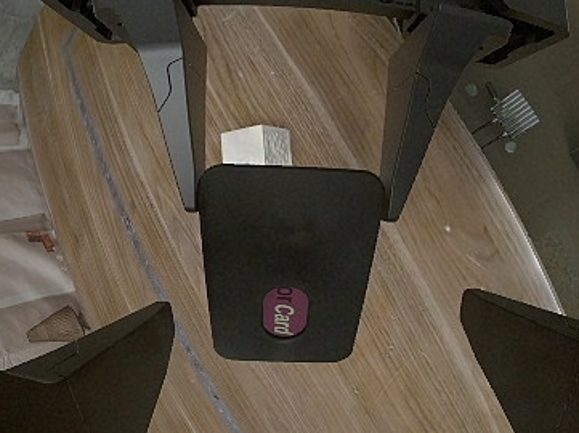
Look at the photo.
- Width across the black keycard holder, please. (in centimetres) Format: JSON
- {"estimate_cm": 6.4}
